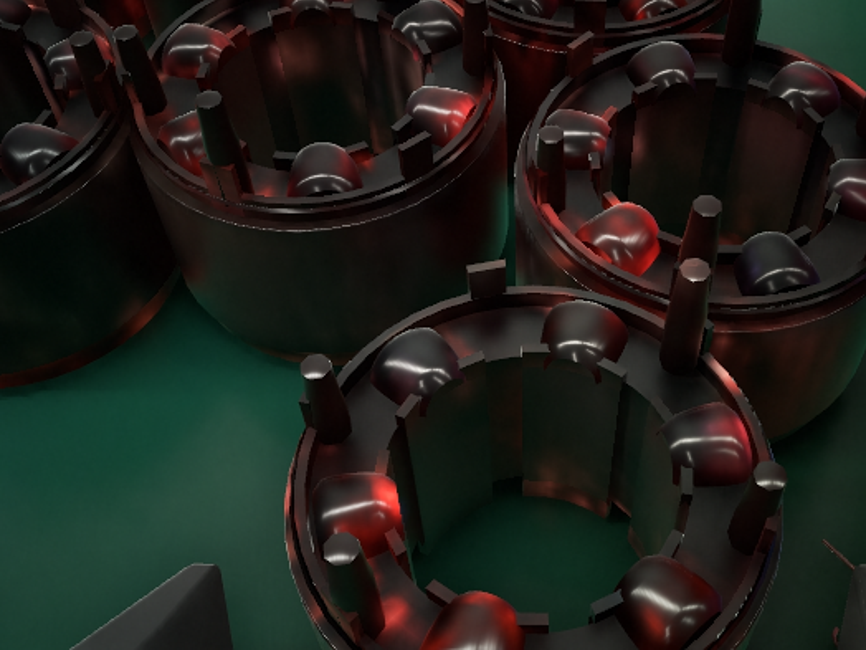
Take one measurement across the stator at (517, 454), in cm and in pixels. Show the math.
Physical size ≈ 4.7 cm
Endpoints: (294, 454), (771, 454)
Size in the image = 771 − 294 = 477 px
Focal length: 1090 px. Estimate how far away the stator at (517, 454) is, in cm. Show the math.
Distance from the camera = focal length × physical size / size in the image = 1090 × 4.7 / 477 = 10.7 cm
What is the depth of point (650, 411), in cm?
11.2
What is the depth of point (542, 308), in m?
0.121
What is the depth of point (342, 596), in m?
0.089
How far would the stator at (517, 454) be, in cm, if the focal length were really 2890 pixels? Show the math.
Distance from the camera = focal length × physical size / size in the image = 2890 × 4.7 / 477 = 28.5 cm
